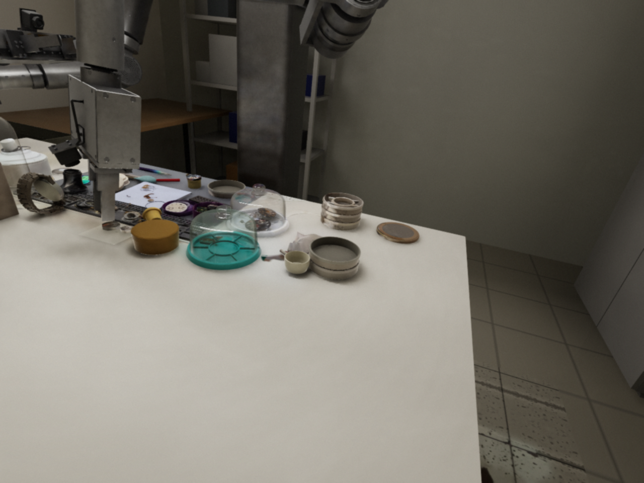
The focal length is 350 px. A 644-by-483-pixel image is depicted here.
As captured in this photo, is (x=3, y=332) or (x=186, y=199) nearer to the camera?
(x=3, y=332)

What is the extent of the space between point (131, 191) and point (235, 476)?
52.9cm

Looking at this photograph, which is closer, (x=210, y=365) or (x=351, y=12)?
(x=210, y=365)

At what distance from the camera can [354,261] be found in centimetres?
44.7

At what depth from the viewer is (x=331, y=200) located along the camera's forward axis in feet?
1.973

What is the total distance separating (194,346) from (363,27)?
20.08 inches

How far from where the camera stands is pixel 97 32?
1.276 ft

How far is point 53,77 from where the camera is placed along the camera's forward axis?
0.779 meters

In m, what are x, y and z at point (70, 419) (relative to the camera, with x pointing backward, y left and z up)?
(-0.255, 0.181, -0.128)

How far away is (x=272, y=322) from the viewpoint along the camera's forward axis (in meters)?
0.368

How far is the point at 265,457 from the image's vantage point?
9.68 inches

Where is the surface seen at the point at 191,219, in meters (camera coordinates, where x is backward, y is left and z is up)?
(-0.556, 0.205, 0.035)

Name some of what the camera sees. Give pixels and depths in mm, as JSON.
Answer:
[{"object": "shallow round container", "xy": [221, 188], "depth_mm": 679}, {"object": "round grey container", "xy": [336, 253], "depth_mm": 480}, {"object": "small cream pot", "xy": [295, 259], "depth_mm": 470}, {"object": "metal watch", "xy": [53, 191], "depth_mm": 514}, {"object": "teal tray", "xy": [218, 265], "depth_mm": 438}]

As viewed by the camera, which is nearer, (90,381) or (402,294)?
(90,381)

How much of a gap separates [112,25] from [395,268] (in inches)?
17.58

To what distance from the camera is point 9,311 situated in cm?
34.2

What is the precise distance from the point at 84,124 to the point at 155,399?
339mm

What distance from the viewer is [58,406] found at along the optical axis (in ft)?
0.860
